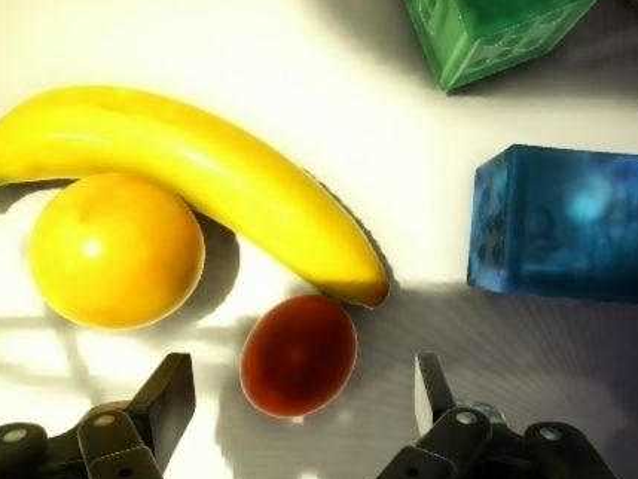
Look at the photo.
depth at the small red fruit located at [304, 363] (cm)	19
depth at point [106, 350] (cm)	23
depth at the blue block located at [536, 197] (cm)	18
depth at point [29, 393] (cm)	23
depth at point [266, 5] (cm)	24
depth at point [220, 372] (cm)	23
